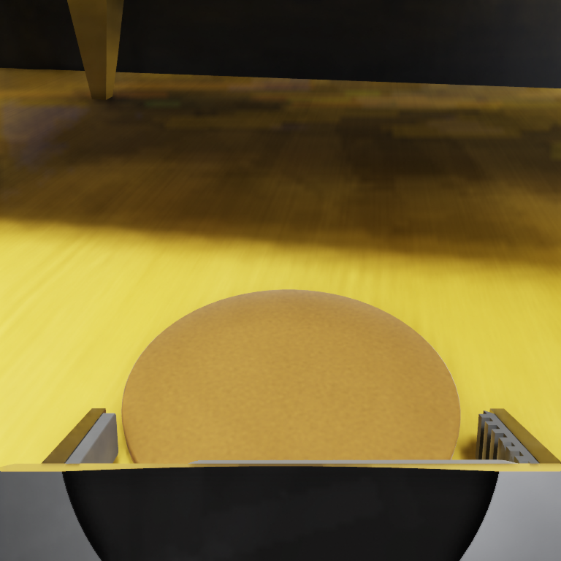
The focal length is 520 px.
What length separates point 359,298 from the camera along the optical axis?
0.651ft

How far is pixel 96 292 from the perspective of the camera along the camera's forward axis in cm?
20.2

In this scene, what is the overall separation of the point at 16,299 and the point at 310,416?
5.01 inches

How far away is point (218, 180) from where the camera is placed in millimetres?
299

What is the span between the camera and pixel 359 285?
0.21 metres

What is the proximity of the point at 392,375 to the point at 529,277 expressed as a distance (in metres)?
0.10

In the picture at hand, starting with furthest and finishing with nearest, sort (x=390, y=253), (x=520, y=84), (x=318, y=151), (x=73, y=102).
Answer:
(x=520, y=84) > (x=73, y=102) > (x=318, y=151) > (x=390, y=253)

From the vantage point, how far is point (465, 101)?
453 millimetres

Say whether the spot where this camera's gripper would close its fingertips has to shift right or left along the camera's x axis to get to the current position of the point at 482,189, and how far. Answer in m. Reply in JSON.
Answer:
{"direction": "right", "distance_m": 0.108}

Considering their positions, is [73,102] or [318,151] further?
[73,102]

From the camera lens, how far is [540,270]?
8.48 inches

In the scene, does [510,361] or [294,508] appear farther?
[510,361]

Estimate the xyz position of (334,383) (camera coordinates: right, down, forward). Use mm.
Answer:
(16, 30, 150)

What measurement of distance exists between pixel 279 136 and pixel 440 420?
0.28 metres

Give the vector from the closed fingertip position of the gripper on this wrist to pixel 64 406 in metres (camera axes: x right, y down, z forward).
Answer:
(-0.068, -0.002, 0.020)

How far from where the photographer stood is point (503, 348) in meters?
0.17

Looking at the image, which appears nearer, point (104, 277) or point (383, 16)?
point (104, 277)

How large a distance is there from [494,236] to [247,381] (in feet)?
0.49

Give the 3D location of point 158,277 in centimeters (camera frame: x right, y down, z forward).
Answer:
(-5.0, -0.1, 21.1)

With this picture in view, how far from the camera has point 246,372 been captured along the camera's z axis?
0.506 feet

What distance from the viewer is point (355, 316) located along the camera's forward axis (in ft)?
0.58

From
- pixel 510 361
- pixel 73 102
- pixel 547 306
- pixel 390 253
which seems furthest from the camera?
pixel 73 102

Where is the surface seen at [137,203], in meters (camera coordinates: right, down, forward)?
(-0.075, -0.041, 0.272)

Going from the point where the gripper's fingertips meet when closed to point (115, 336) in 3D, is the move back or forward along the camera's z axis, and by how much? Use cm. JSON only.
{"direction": "forward", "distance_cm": 4.7}

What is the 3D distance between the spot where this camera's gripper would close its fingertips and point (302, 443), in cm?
0.3

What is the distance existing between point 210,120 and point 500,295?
11.06 inches

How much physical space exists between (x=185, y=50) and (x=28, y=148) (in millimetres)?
300
